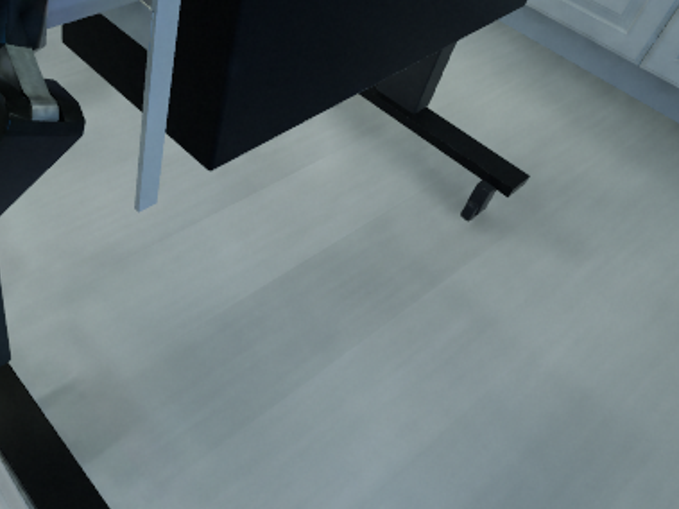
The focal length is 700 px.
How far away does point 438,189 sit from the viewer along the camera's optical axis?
1.55 m

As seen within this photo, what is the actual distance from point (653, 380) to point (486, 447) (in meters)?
0.36

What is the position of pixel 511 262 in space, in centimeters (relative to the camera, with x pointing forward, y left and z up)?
(146.8, -30.7, -0.5)

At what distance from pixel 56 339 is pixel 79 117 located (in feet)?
3.21

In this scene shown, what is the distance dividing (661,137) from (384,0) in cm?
129.0

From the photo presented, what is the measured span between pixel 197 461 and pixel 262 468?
0.09 metres

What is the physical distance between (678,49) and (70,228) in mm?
1442

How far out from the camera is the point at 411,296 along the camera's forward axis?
1.34 m

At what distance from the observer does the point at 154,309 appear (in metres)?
1.16

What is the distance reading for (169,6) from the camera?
34.1cm

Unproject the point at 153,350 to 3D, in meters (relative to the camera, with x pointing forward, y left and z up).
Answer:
(1.113, 0.305, -0.152)

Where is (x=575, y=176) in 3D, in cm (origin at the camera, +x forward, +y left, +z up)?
(170.4, -49.7, 18.5)

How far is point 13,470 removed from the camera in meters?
0.85

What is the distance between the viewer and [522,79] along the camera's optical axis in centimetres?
192.8

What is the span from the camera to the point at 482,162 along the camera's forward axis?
1.48 meters

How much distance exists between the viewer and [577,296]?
145.5 centimetres

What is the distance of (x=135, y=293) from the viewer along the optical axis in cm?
117.0
